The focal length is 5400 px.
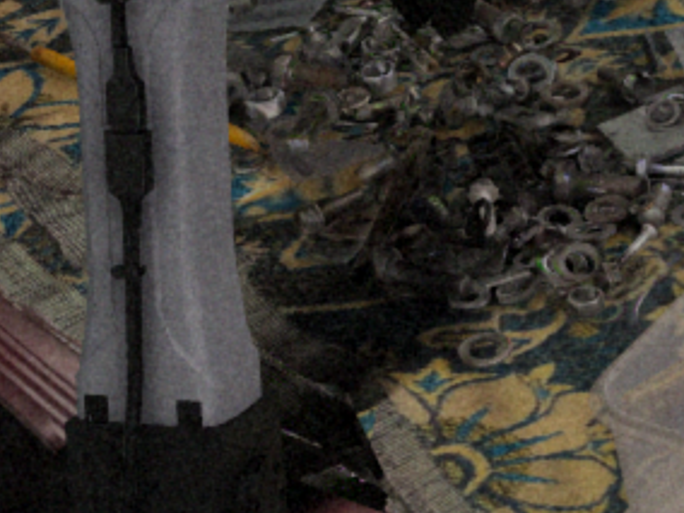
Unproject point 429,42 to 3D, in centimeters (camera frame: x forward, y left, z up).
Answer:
(259.8, -4.2, 10.3)

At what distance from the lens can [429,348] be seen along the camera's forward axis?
238.9 centimetres

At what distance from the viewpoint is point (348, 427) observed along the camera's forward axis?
7.759 feet

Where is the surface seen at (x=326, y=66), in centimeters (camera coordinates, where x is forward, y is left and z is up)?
(257.5, 0.7, 9.1)

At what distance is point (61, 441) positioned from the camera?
2.432m

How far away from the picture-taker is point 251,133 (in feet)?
8.394

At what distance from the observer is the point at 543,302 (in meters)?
2.403

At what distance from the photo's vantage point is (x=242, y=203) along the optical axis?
251.1 cm

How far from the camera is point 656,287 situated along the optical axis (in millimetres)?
2397

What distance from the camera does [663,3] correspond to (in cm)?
259.0

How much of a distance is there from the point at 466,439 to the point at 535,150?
212mm

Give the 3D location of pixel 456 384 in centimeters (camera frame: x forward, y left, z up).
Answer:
(236.0, -5.0, -5.6)

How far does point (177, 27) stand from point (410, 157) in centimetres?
44.5

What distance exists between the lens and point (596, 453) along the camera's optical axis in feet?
7.553
